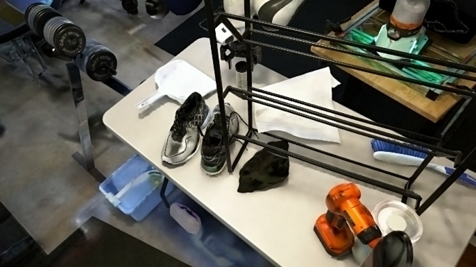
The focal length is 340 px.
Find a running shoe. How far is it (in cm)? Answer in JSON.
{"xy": [180, 136], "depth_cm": 115.3}
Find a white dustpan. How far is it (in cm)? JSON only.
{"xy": [172, 75], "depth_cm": 141.1}
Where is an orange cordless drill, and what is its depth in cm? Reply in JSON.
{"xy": [332, 230], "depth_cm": 91.4}
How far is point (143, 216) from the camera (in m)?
1.99
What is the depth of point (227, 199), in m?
1.08
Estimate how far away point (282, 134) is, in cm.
119.2
